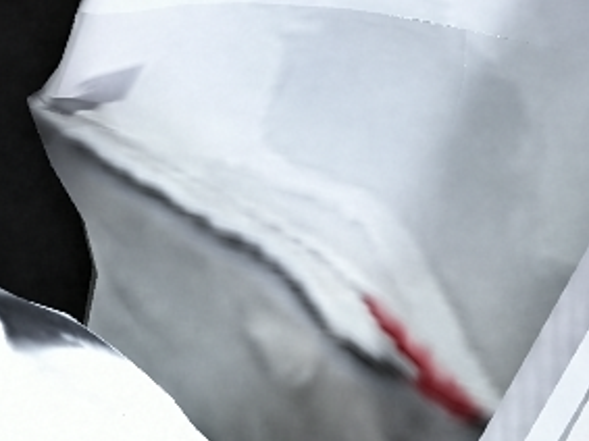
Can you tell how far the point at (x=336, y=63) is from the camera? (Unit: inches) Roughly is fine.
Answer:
6 inches
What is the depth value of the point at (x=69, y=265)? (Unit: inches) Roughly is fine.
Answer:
7 inches
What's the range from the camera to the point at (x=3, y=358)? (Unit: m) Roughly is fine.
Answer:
0.12 metres
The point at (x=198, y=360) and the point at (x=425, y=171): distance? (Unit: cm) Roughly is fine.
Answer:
3 centimetres
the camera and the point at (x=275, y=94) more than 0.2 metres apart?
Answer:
No
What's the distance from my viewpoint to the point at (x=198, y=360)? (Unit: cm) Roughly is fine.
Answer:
17 centimetres
